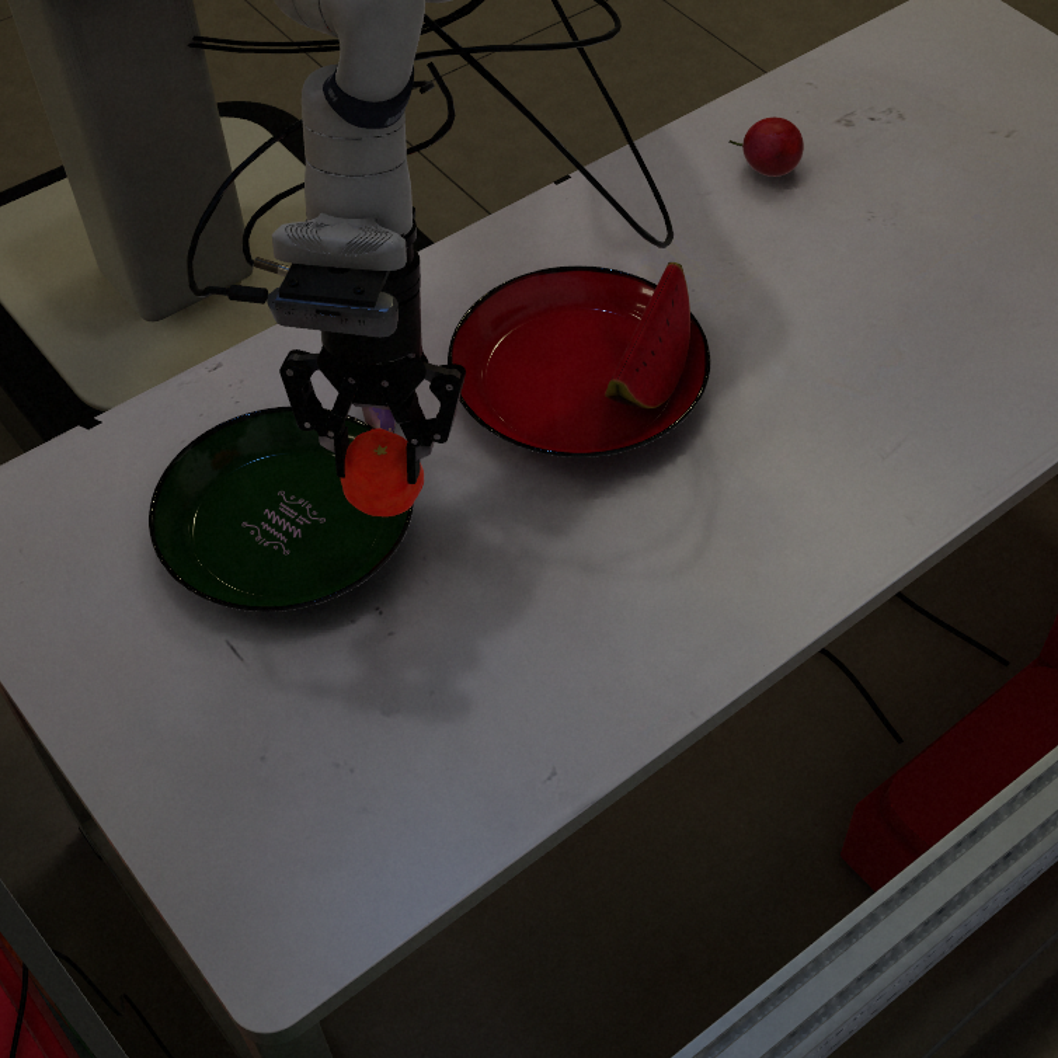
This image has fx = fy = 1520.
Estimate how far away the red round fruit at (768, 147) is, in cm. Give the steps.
Actual size ≈ 6.1 cm
Edge pixels: (750, 165), (794, 124)
Apparent size = sqrt((794 - 750)^2 + (165 - 124)^2) = 60 px
Distance = focal length * actual size / apparent size = 1520 * 6.1 / 60 = 154.5 cm
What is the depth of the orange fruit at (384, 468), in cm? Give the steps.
Actual size ≈ 6.9 cm
Edge pixels: (376, 516), (391, 432)
Apparent size = sqrt((391 - 376)^2 + (516 - 432)^2) = 85 px
Distance = focal length * actual size / apparent size = 1520 * 6.9 / 85 = 123.4 cm
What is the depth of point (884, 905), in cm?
119.3
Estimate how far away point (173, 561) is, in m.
1.27
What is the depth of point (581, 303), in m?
1.50
